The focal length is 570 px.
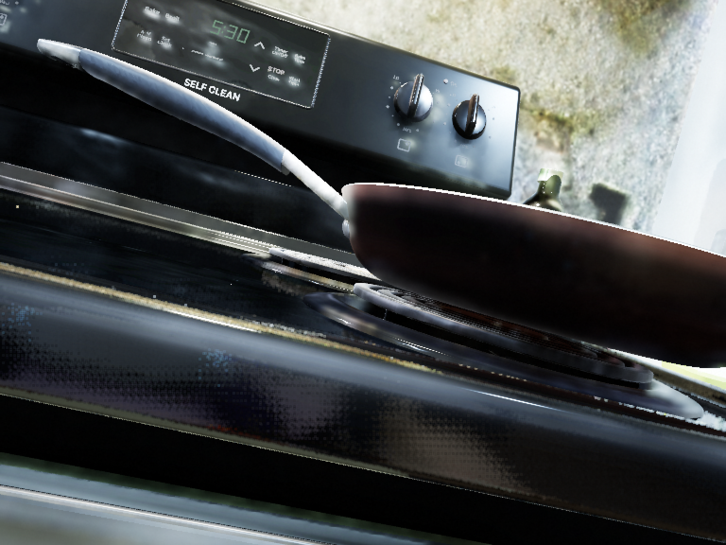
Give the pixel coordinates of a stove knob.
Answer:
(413, 96)

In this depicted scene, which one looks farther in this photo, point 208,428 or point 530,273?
point 530,273

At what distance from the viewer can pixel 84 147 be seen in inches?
26.52

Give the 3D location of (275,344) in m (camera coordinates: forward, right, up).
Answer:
(0.121, -0.019, -0.015)

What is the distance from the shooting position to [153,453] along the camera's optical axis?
5.33 inches

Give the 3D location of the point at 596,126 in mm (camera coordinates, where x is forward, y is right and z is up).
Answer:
(821, 338, 212)

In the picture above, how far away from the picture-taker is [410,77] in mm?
700

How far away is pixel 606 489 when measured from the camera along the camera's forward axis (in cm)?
13.2

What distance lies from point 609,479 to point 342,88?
618 mm

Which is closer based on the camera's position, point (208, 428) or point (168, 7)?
point (208, 428)

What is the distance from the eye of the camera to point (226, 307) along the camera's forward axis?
0.620 feet

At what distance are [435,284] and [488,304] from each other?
2.2cm

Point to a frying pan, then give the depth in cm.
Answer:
[609,268], 18.0 cm

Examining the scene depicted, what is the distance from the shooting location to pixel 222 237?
0.66m

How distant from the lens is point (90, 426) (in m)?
0.13

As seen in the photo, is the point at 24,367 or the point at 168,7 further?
the point at 168,7

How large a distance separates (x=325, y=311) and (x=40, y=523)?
5.37 inches

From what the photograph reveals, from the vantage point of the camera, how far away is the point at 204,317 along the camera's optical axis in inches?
4.76

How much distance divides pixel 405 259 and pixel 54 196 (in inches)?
21.81
